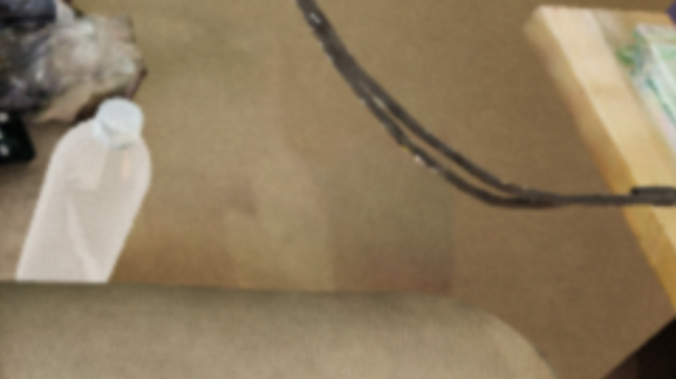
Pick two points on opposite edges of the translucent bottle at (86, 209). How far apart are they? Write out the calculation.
Actual size ~ 6.2 cm
Edge pixels: (39, 194), (132, 225)
Size in the image = sqrt((132 - 39)**2 + (225 - 194)**2) = 98 px
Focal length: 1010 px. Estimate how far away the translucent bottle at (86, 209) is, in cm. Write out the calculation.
Distance from the camera = focal length * actual size / size in the image = 1010 * 6.2 / 98 = 63.9 cm
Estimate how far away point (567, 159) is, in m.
2.011
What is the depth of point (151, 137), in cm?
170.5
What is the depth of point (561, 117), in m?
2.096
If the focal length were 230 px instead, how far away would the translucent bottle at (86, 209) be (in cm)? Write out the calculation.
Distance from the camera = focal length * actual size / size in the image = 230 * 6.2 / 98 = 14.6 cm
